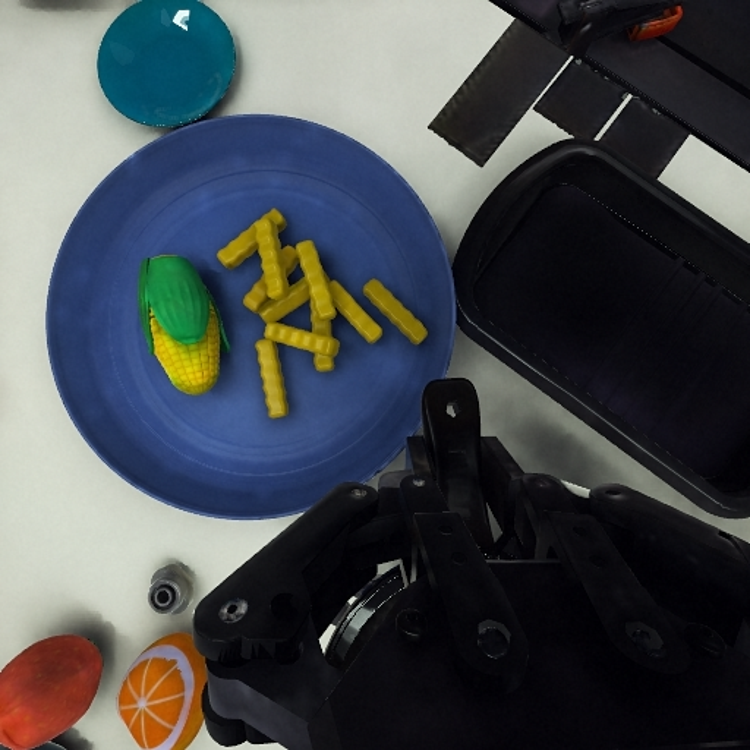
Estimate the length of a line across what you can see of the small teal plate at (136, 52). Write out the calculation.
True size ≈ 10.0 cm
Endpoints: (96, 63), (235, 63)
Size in the image = 235 - 96 = 139 px
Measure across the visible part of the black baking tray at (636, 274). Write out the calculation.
True size ≈ 15.1 cm
Endpoints: (574, 415), (717, 221)
Size in the image = sqrt((717 - 574)^2 + (415 - 221)^2) = 241 px
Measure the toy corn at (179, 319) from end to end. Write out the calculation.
True size ≈ 8.5 cm
Endpoints: (160, 255), (202, 393)
Size in the image = sqrt((202 - 160)^2 + (393 - 255)^2) = 144 px
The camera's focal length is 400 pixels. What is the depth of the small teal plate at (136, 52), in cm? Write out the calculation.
Depth = focal length * true size / size in the image = 400 * 10.0 / 139 = 28.8 cm
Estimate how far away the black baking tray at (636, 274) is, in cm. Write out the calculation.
Depth = focal length * true size / size in the image = 400 * 15.1 / 241 = 25.1 cm
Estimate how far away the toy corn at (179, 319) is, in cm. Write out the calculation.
Depth = focal length * true size / size in the image = 400 * 8.5 / 144 = 23.6 cm
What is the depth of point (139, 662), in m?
0.236
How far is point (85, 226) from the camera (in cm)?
25.3
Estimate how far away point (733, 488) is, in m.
0.249
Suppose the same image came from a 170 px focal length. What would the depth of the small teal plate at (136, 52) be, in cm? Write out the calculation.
Depth = focal length * true size / size in the image = 170 * 10.0 / 139 = 12.2 cm
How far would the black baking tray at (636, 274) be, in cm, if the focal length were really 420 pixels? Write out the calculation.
Depth = focal length * true size / size in the image = 420 * 15.1 / 241 = 26.3 cm
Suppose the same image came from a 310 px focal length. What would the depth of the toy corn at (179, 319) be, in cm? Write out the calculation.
Depth = focal length * true size / size in the image = 310 * 8.5 / 144 = 18.3 cm
